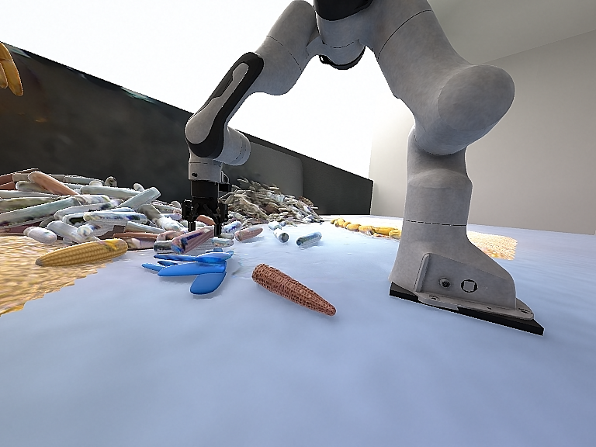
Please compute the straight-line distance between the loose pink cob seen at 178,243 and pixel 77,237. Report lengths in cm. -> 26.6 cm.
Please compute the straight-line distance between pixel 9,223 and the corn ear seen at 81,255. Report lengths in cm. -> 29.8 cm.
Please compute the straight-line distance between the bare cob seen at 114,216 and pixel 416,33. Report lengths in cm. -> 84.8 cm.
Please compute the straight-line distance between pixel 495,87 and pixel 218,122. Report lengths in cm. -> 47.5 cm.
